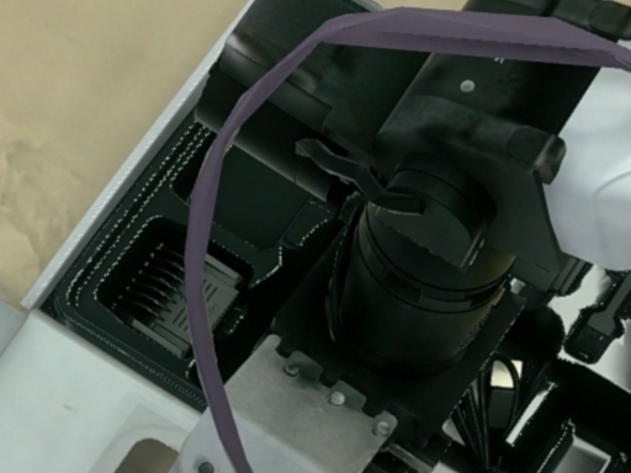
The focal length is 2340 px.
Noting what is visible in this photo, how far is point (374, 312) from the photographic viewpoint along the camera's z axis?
841 mm

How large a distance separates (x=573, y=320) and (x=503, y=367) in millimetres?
39

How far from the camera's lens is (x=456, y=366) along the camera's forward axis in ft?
2.869

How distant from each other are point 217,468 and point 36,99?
340mm

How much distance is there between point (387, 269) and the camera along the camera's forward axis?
2.705 feet

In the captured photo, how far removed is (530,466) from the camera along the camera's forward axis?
1011 millimetres

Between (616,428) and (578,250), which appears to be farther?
(616,428)

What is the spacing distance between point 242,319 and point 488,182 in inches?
12.45

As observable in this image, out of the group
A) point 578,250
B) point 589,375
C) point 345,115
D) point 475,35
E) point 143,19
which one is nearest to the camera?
point 475,35

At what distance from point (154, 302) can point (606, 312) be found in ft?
0.638

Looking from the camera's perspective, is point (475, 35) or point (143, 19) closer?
point (475, 35)

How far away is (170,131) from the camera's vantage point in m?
1.045

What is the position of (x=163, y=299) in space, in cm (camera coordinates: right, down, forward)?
(-6.6, 2.7, 101.5)

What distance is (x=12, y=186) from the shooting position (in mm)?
1096

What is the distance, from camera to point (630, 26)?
0.716 meters

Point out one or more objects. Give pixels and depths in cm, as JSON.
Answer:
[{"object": "small black cleaning brush", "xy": [584, 343], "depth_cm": 100.0}, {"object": "black coiled charging cable", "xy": [500, 392], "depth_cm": 101.2}]

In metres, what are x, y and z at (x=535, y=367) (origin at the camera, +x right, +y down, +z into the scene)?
(0.096, 0.057, 1.025)

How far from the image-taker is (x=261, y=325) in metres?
1.032
